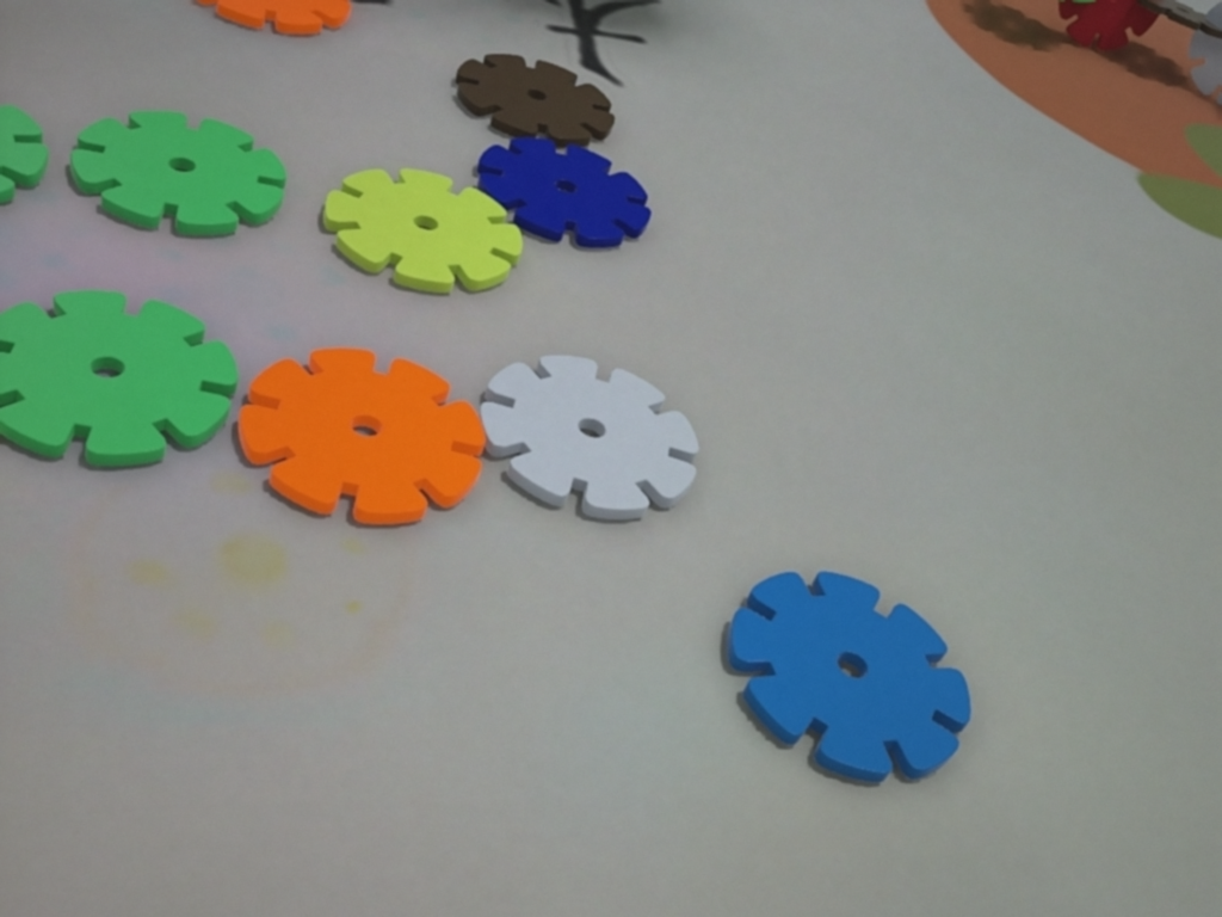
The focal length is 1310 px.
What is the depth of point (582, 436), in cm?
19.0
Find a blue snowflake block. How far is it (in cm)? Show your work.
Location: (908, 730)
Edges: (741, 607), (958, 746)
Size in the image = √((958 − 741)² + (746 − 607)²) = 258 px
Actual size ≈ 3.2 cm
Distance = focal length × actual size ÷ size in the image = 1310 × 3.2 ÷ 258 = 16.2 cm
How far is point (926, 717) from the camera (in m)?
0.168
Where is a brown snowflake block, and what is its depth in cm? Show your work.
Location: (548, 88)
Edges: (456, 83), (615, 117)
Size in the image = √((615 − 456)² + (117 − 83)²) = 163 px
Actual size ≈ 3.3 cm
Distance = focal length × actual size ÷ size in the image = 1310 × 3.3 ÷ 163 = 26.5 cm
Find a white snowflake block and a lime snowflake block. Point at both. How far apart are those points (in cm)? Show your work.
White snowflake block: pixel (545, 459), depth ≈ 18.4 cm
Lime snowflake block: pixel (360, 220), depth ≈ 21.4 cm
Difference in the image plane ≈ 5.0 cm
Depth difference = 21.4 − 18.4 = 3.0 cm
Total distance = √(difference in the image plane² + depth difference²) = √(5.0² + 3.0²) = 5.8 cm
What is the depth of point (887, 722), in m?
0.165
